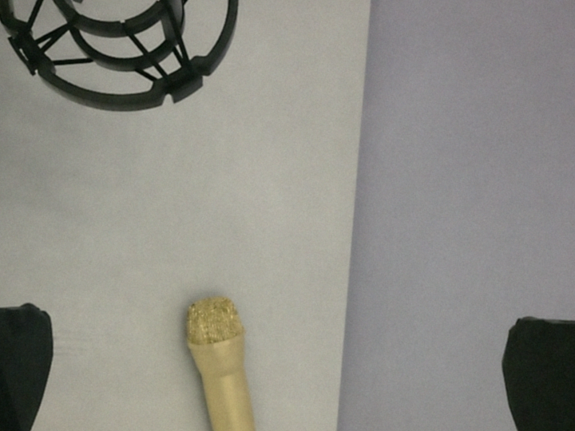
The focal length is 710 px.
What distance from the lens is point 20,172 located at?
1.686ft

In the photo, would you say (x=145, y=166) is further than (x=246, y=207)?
No

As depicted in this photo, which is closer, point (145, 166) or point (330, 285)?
point (145, 166)

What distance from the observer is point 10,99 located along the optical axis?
51.2 cm

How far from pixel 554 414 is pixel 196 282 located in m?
0.525

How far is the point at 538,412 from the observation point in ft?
0.381

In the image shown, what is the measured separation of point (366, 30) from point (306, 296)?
0.315m

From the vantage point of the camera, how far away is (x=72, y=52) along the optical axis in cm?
54.9

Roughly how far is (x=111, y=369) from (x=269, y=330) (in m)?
0.172

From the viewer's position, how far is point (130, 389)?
568 millimetres

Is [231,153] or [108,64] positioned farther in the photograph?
[231,153]

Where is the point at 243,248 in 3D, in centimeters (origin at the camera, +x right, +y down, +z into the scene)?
(-4.1, 3.1, 66.1)

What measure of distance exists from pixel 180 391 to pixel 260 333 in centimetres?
10.2

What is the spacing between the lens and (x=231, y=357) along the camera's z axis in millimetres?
584

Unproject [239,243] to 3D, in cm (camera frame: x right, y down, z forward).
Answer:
(-4.4, 2.6, 65.8)

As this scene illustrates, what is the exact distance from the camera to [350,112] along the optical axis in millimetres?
781

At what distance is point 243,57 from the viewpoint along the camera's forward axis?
26.58 inches
